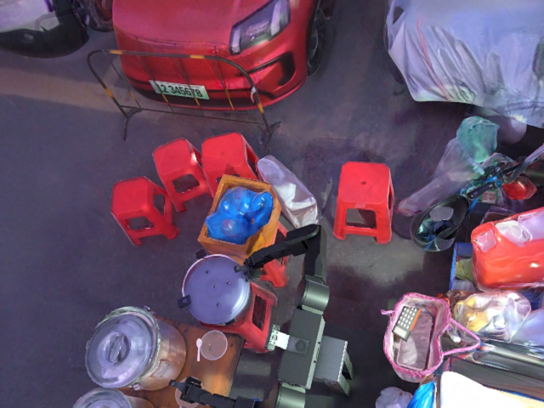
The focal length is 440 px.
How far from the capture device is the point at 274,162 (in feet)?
9.777

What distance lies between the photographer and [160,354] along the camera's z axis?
194.6cm

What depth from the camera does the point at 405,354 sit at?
199.7 centimetres

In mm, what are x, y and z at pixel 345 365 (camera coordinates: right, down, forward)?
(330, 728, 1980)

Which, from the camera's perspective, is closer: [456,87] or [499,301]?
[499,301]

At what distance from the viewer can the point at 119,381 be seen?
6.004 feet

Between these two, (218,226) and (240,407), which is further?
(218,226)

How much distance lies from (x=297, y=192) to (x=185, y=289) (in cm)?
96.9

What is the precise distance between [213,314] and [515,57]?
2.215 metres

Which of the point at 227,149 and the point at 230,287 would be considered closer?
the point at 230,287

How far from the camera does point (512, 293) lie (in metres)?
2.001

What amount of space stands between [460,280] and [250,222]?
119.2cm

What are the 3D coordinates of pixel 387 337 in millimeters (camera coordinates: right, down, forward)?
(504, 586, 1930)

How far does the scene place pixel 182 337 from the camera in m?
2.236

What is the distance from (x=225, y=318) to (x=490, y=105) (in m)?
2.062

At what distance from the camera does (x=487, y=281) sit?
7.105ft

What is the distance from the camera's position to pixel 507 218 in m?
2.057

